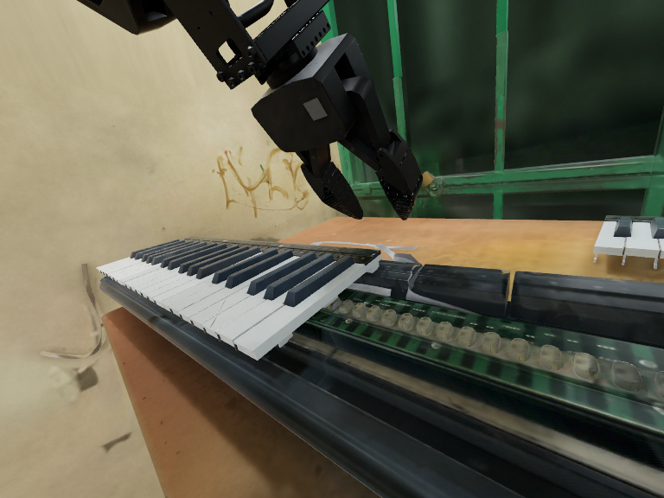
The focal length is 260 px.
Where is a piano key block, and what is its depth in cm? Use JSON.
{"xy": [247, 312], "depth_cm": 21.1}
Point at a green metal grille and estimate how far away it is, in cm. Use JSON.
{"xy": [653, 164], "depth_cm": 42.0}
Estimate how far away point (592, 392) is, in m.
0.122
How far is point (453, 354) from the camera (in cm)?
15.9
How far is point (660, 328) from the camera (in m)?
0.155
